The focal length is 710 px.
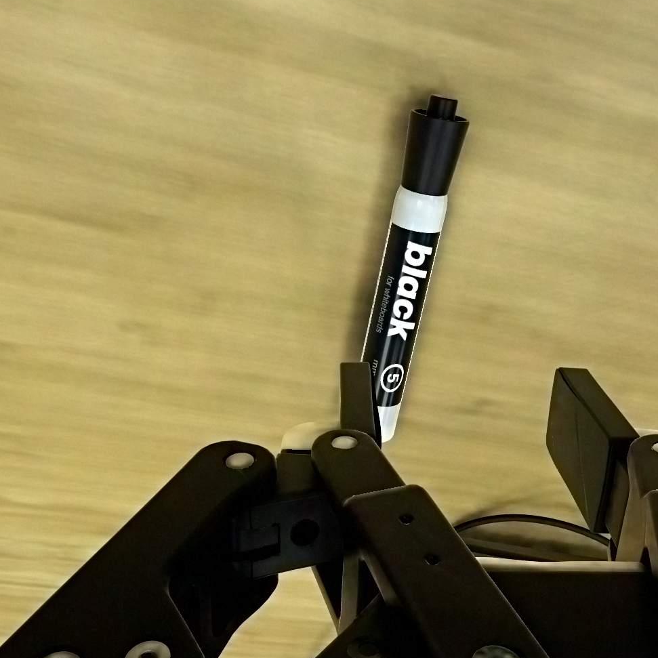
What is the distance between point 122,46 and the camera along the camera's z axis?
0.211 metres

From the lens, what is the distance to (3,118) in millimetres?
216

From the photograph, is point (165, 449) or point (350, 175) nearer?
point (350, 175)

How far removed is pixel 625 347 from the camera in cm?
27.7

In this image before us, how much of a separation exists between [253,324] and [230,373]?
0.86 inches

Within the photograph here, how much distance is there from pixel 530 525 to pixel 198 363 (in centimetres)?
16.6

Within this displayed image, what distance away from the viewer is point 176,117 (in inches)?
8.72

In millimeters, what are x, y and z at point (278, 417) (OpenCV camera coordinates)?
(-19, 35, 273)

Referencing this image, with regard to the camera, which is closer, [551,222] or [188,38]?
[188,38]

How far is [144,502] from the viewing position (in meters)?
0.283

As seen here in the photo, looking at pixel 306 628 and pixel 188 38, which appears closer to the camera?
pixel 188 38

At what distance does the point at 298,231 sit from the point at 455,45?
0.250 feet

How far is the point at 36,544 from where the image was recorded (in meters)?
0.286

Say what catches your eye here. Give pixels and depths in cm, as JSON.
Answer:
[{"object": "black cable", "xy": [511, 517], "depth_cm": 29.7}, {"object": "black marker", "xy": [406, 236], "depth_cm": 22.9}]

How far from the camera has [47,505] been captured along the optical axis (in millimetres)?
278

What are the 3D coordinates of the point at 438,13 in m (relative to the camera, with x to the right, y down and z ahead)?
(0.033, -0.095, 0.217)

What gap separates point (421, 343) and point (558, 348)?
0.180ft

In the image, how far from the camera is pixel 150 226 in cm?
23.5
